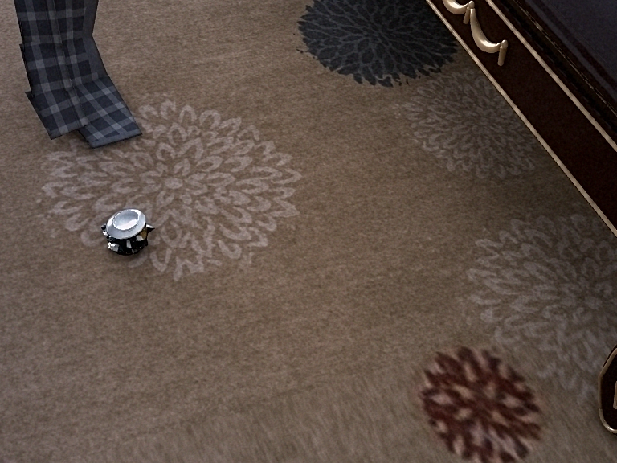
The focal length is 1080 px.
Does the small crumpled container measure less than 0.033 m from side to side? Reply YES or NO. NO
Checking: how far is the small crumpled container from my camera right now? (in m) Estimated at 1.71 m.
